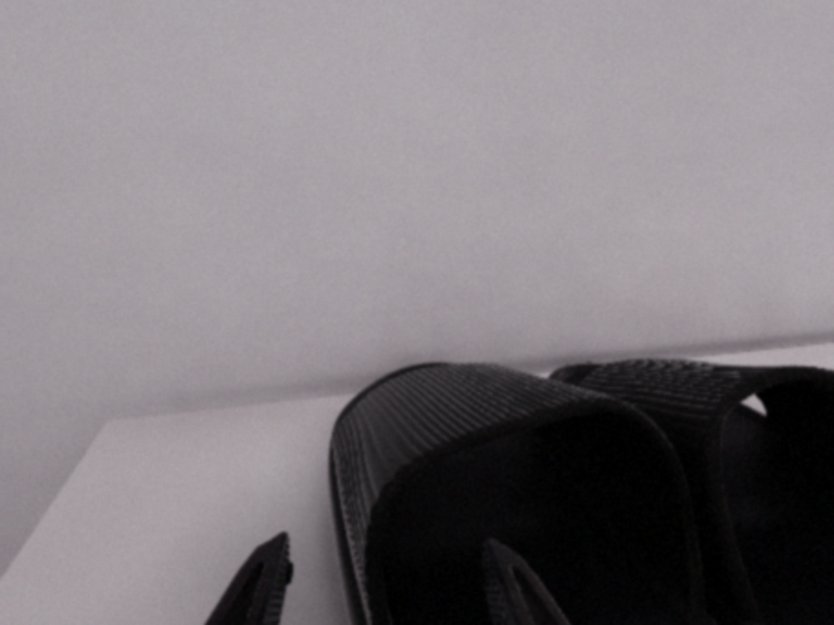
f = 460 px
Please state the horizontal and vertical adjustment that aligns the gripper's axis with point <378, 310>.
Right 0.1 centimetres, then up 1.4 centimetres.
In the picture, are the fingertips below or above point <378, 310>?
Below.
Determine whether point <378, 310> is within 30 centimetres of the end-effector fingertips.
Yes.
